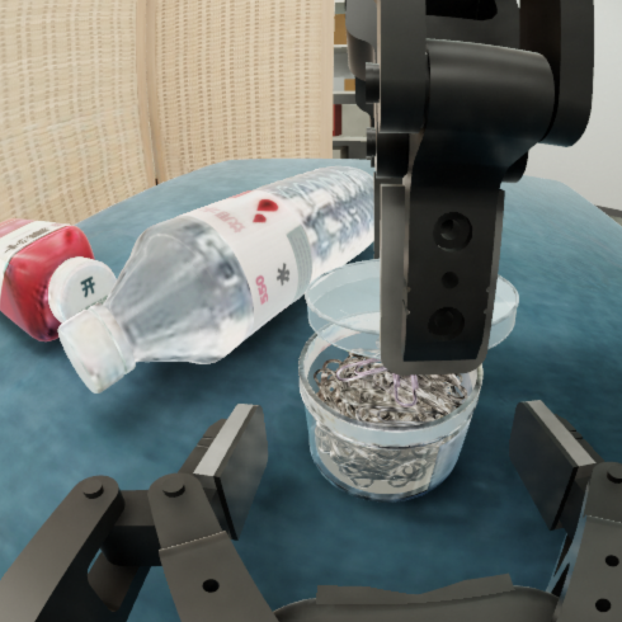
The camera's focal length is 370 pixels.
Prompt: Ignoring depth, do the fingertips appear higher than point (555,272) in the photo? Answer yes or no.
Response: No.

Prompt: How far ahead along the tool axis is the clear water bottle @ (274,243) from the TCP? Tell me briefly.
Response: 2.6 inches in the pointing direction.

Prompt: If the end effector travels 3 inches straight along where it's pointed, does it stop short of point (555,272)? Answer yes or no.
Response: yes

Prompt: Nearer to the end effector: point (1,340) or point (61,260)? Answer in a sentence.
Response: Pretty sure it's point (61,260).

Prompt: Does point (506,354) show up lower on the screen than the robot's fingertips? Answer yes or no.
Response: No.

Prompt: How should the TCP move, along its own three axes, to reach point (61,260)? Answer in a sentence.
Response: In the gripper frame, the offset from the fingertips to point (61,260) is 7.0 inches to the left, 2.0 inches up and 2.2 inches forward.

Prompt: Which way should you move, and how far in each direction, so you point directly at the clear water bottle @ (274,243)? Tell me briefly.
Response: 2.0 inches to the left and 2.1 inches up, roughly.

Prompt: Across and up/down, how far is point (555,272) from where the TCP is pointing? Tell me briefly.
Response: Approximately 5.5 inches to the right and 1.1 inches up.

